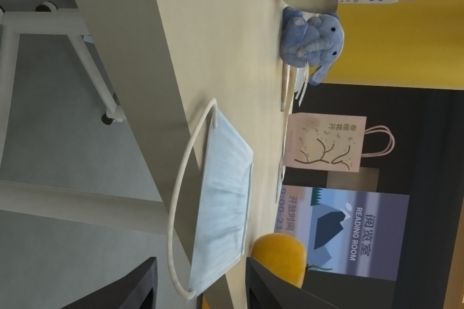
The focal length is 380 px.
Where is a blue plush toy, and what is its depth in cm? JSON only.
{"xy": [308, 48], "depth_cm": 50.6}
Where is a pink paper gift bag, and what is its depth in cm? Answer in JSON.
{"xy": [306, 139], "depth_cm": 99.1}
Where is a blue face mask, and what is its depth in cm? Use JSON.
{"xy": [229, 217], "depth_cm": 24.5}
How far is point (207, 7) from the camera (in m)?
0.15
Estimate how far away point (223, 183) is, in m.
0.21
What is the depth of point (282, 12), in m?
0.52
